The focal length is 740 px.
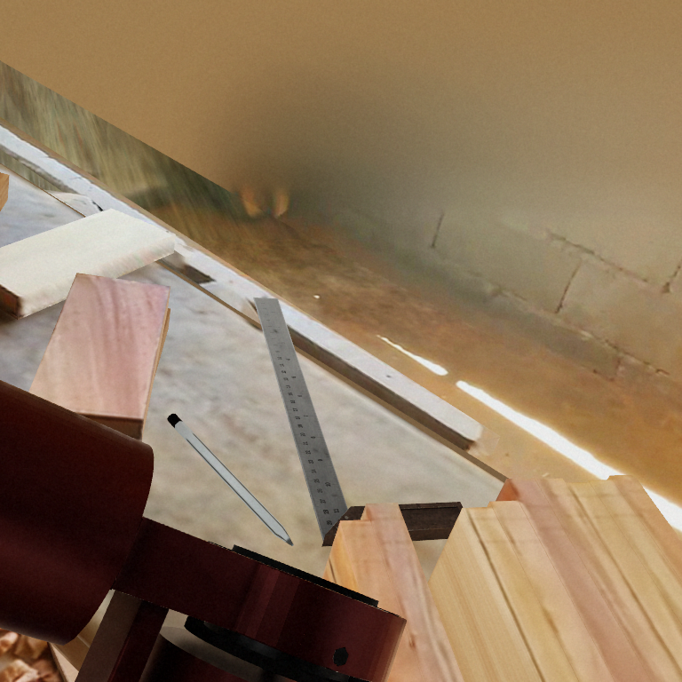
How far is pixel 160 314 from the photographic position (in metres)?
0.61

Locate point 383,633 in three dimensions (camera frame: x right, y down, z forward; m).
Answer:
(0.013, 0.093, 0.237)

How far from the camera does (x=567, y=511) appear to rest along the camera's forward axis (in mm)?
474

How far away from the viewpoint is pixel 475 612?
0.43 m

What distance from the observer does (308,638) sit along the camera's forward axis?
8.78 inches

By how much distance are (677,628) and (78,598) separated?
0.35m

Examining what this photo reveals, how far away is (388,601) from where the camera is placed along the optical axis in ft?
1.27

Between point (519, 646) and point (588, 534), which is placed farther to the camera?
point (588, 534)

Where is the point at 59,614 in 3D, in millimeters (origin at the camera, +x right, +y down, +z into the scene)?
(-76, 74, 201)

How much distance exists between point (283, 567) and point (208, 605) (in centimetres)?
2.8

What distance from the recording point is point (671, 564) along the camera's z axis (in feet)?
1.50

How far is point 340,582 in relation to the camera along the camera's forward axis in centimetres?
42.1

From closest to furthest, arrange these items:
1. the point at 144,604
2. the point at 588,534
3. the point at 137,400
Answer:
1. the point at 144,604
2. the point at 588,534
3. the point at 137,400

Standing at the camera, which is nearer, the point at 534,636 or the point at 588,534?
the point at 534,636

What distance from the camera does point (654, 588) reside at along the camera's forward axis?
1.435ft

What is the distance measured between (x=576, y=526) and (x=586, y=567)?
0.03 m

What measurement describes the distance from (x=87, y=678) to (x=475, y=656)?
0.882 feet
